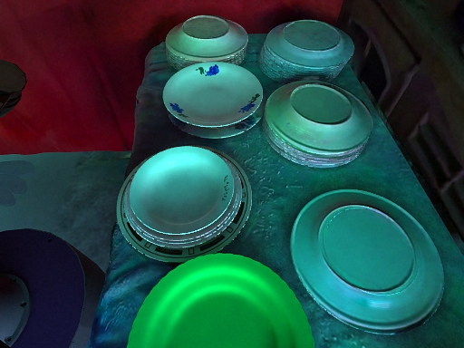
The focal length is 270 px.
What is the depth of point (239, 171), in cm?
55.2
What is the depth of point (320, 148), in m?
0.568
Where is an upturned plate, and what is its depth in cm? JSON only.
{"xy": [372, 266], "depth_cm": 43.3}
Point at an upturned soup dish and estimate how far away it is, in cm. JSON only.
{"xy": [333, 109], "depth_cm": 59.4}
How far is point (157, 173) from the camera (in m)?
0.528
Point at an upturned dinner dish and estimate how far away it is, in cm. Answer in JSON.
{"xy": [317, 39], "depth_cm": 72.6}
